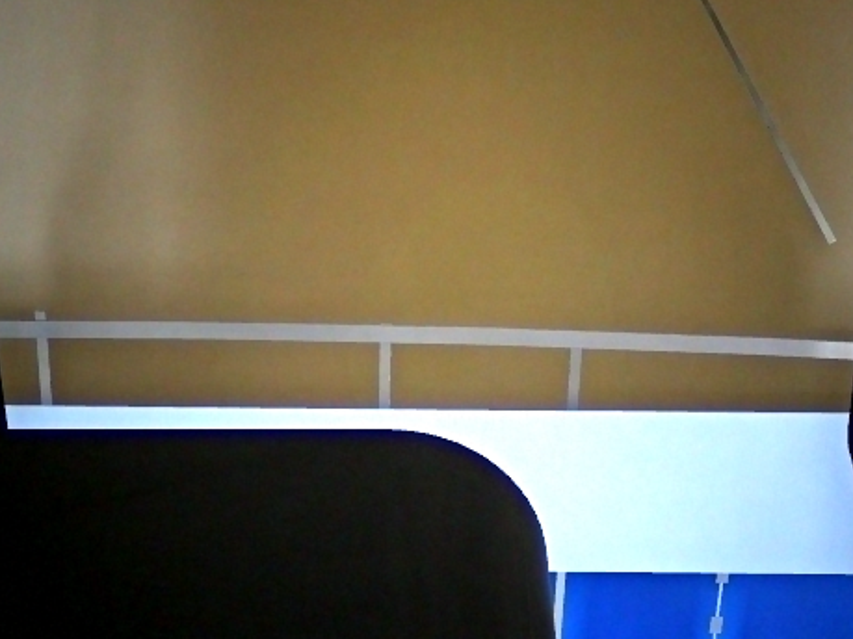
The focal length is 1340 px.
the surface at column 840, row 578 L-R distance from jaws ... 5 cm right.
wrist-cam TCP alignment to the surface at column 636, row 589 ... 2 cm right, 3 cm down.
required lateral move for the surface at column 748, row 342 ... Right.
remaining end effector advance to the surface at column 840, row 578 ... 1 cm.
the surface at column 636, row 589 forward distance from tips along the approach axis ... 1 cm.
Aim at the surface at column 840, row 578 image vertical direction ... Down.
